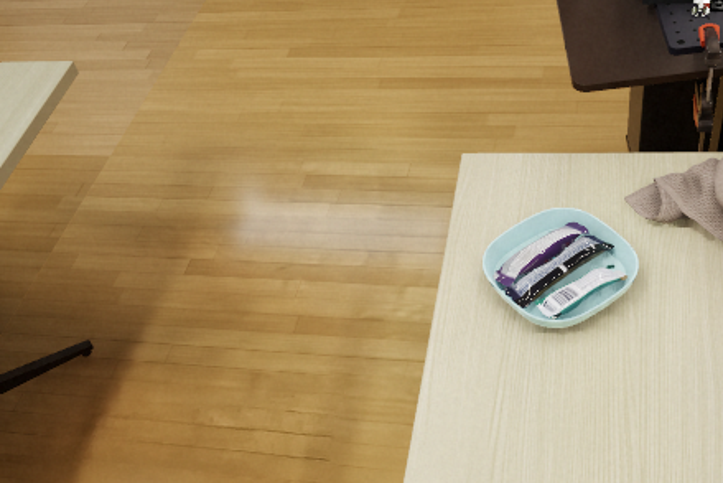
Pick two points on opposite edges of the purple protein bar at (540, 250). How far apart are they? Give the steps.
Actual size ≈ 14.2 cm
Endpoints: (497, 280), (581, 224)
Size in the image = √((581 − 497)² + (280 − 224)²) = 101 px
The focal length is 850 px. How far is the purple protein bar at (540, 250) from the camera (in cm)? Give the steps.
Depth = focal length × actual size ÷ size in the image = 850 × 14.2 ÷ 101 = 119.5 cm
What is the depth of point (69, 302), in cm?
225.8
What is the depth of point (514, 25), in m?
2.790
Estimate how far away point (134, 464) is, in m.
1.906
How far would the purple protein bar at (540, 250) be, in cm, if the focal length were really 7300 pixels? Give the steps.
Depth = focal length × actual size ÷ size in the image = 7300 × 14.2 ÷ 101 = 1026.3 cm
